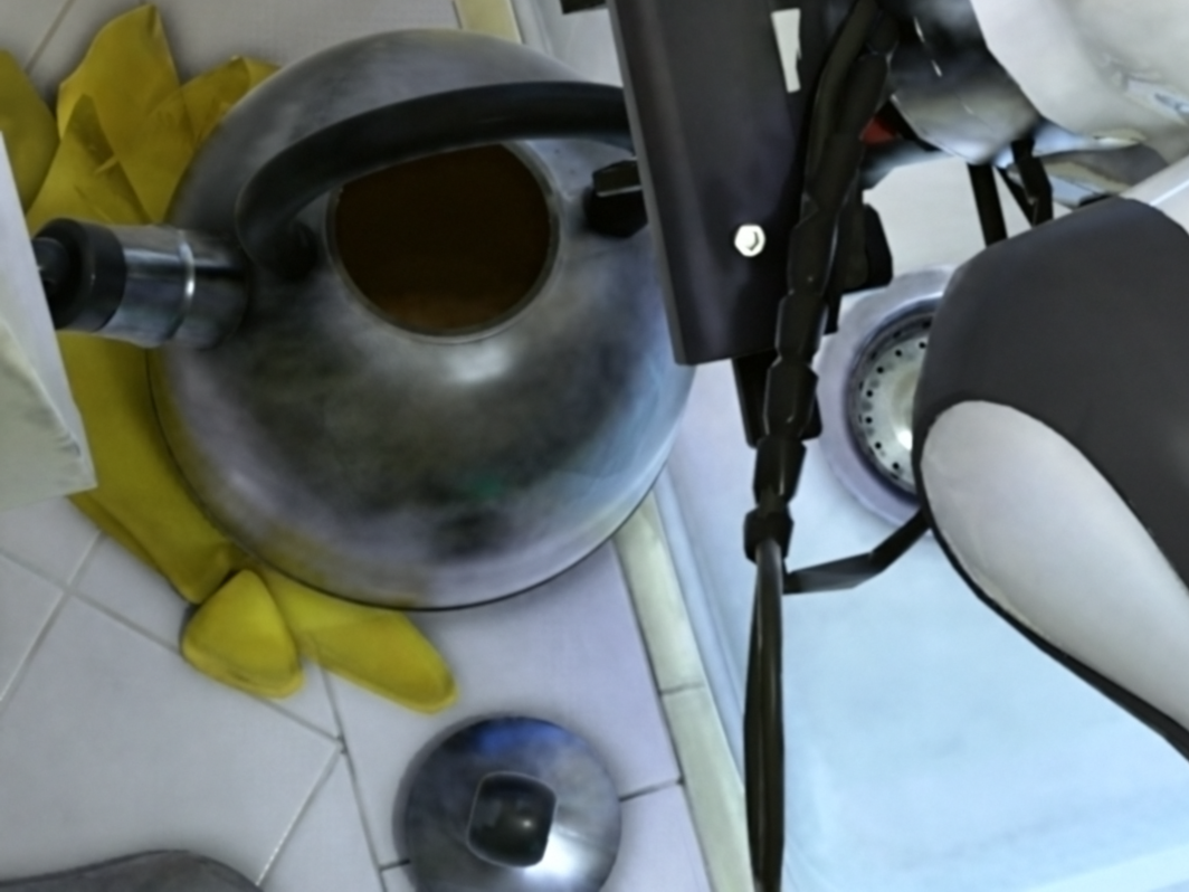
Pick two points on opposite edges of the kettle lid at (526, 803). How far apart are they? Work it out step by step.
Actual size ≈ 7.3 cm
Opposite edges: (406, 803), (620, 803)
Size in the image = 620 − 406 = 214 px
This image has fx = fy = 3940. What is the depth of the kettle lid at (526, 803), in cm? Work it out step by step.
Depth = focal length × actual size ÷ size in the image = 3940 × 7.3 ÷ 214 = 134.4 cm
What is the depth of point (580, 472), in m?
1.28
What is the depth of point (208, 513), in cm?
135.2
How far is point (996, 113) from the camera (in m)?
0.93
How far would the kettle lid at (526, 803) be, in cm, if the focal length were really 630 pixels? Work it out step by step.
Depth = focal length × actual size ÷ size in the image = 630 × 7.3 ÷ 214 = 21.5 cm
